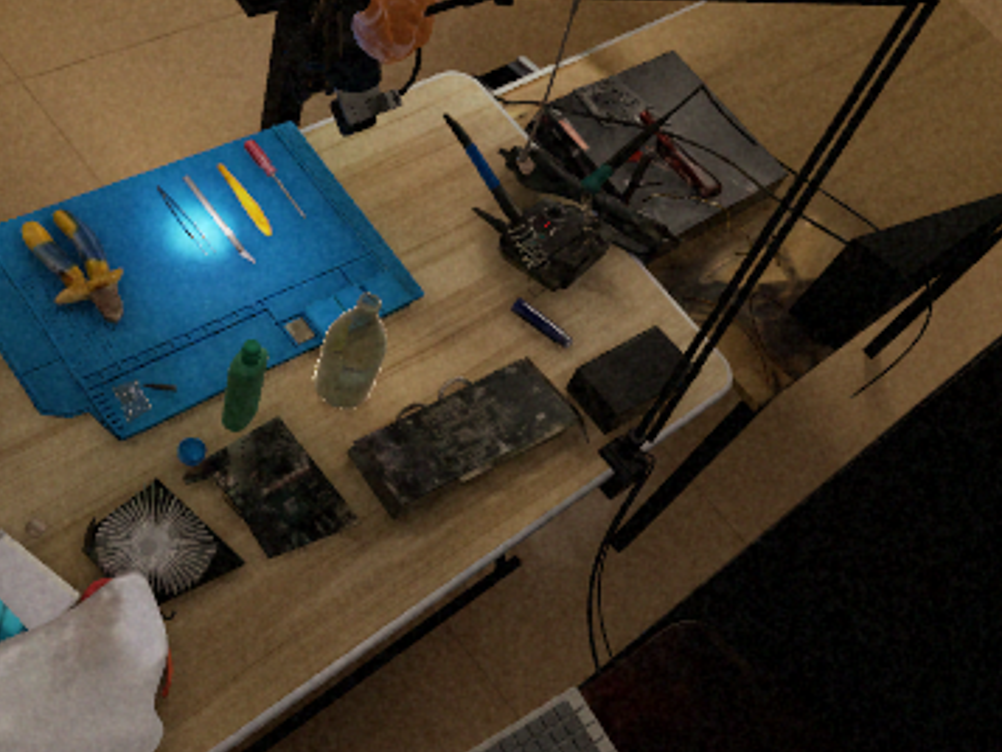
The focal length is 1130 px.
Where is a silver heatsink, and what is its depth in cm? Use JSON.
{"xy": [169, 562], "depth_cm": 111.2}
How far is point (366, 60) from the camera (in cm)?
113.6
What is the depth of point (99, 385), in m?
1.19
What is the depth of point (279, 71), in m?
1.68
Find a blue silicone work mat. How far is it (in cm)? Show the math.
Location: (183, 293)
Edge pixels: (5, 359), (349, 196)
Size in pixels = √((349 - 5)² + (359 - 196)²) = 381 px
Real size ≈ 44.7 cm
Distance from the camera = focal length · real size / size in pixels = 1130 · 44.7 / 381 = 132.6 cm
